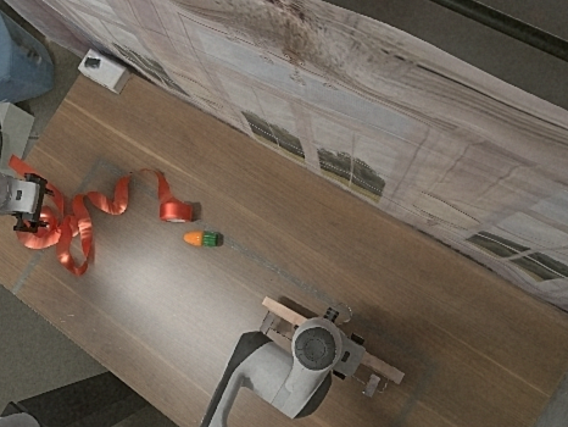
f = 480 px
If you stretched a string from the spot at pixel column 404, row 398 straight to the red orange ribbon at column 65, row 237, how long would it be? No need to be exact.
98 cm
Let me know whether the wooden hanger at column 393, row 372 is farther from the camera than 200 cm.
no
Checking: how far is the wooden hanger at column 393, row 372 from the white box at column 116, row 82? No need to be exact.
105 cm
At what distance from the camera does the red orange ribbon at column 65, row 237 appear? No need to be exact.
129 cm
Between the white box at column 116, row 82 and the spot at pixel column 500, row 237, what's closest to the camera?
the spot at pixel column 500, row 237
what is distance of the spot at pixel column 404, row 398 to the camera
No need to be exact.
117 cm
